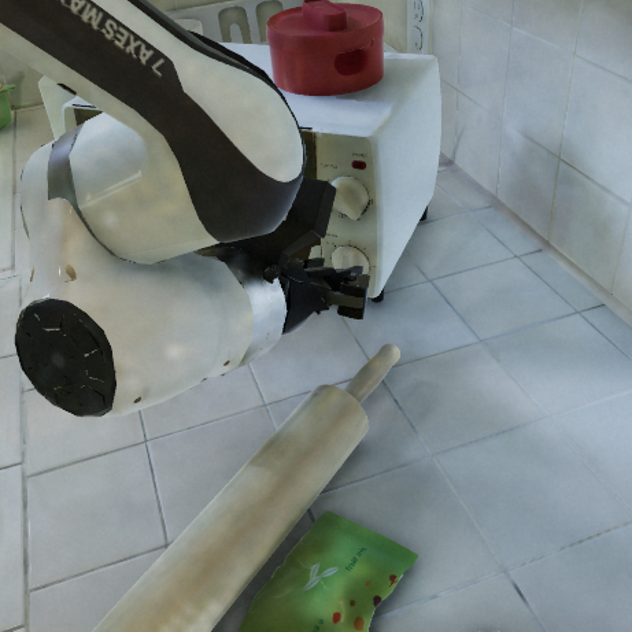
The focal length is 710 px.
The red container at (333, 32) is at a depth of 27.5 in.
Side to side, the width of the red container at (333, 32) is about 4.6 in.
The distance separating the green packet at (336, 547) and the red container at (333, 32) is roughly 18.7 in.
